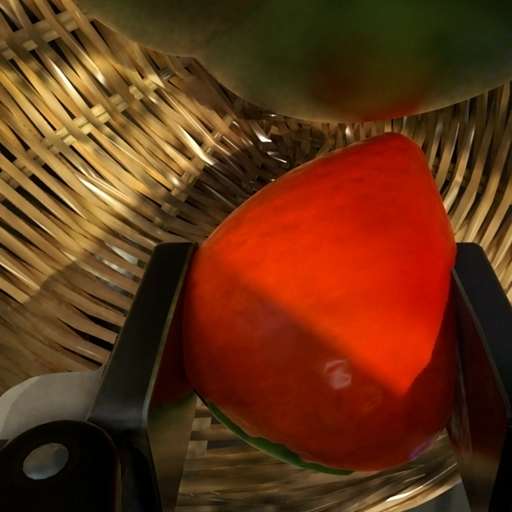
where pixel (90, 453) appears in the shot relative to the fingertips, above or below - below
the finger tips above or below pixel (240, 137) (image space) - below
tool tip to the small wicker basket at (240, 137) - 5 centimetres
